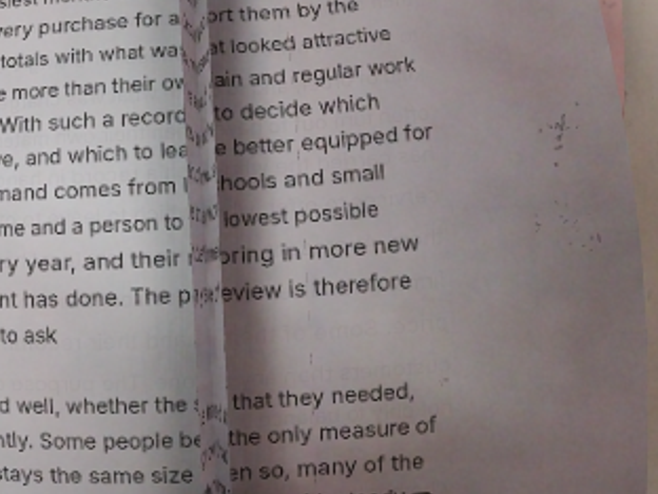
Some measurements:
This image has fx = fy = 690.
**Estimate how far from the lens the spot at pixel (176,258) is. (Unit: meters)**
0.100

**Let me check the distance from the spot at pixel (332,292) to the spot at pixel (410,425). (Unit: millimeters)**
23

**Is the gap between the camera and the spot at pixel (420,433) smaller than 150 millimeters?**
yes

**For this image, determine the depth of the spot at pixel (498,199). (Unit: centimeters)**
10.3

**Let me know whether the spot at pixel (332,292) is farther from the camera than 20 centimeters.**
no

